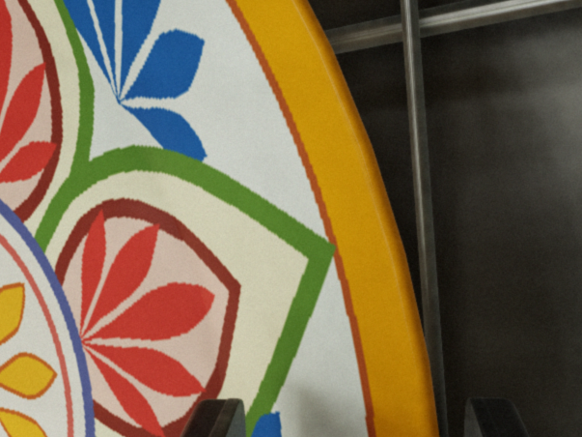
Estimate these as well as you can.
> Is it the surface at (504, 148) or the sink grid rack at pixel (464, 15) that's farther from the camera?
Comparing how far the surface at (504, 148) and the sink grid rack at pixel (464, 15) are from the camera, the farther is the surface at (504, 148).
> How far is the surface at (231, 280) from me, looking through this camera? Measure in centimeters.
The distance from the camera to the surface at (231, 280) is 13.5 centimeters.
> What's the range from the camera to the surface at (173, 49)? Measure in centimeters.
The camera is separated from the surface at (173, 49) by 13.2 centimeters.
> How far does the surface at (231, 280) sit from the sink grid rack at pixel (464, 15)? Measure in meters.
A straight line from the sink grid rack at pixel (464, 15) to the surface at (231, 280) would be 0.054 meters long.
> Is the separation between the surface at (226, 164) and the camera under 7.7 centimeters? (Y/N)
N
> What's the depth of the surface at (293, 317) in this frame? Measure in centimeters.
The depth of the surface at (293, 317) is 12.0 centimeters.
